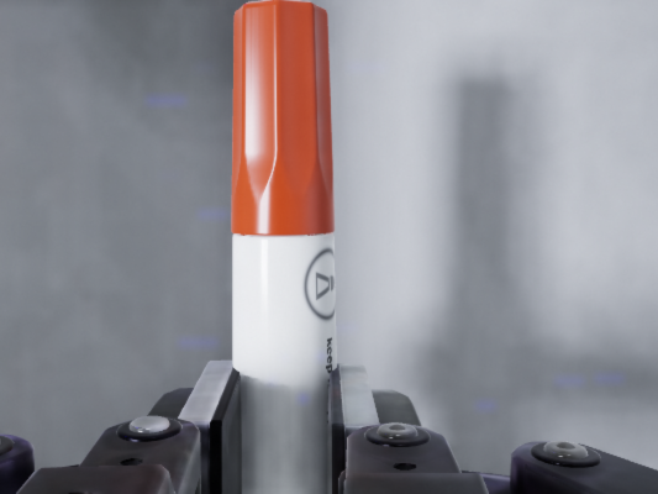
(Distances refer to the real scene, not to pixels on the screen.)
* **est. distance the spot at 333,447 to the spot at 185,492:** 1.0 inches.
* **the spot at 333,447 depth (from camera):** 4.0 inches.
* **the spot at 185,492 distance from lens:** 3.2 inches.
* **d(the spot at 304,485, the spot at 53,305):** 3.5 inches.
